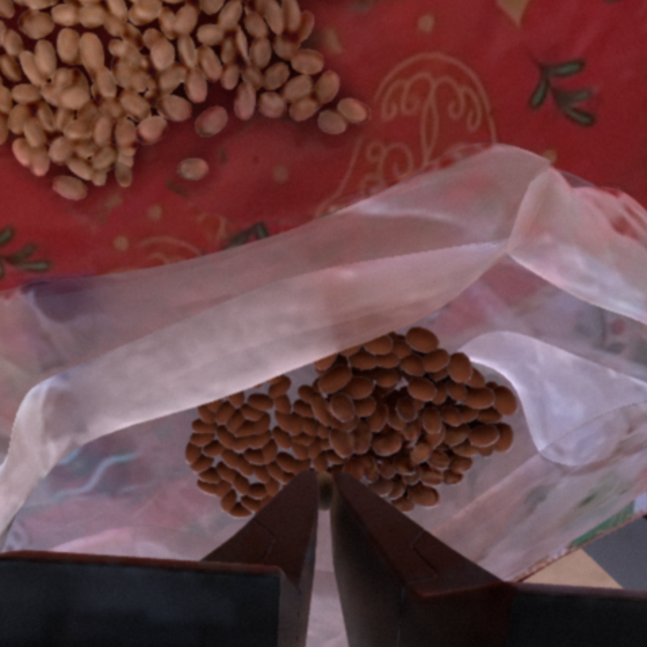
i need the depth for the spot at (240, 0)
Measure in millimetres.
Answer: 129 millimetres
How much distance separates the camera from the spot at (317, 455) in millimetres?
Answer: 145 millimetres
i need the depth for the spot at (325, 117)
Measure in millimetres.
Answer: 132 millimetres
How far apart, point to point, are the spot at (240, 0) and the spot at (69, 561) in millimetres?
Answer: 151 millimetres
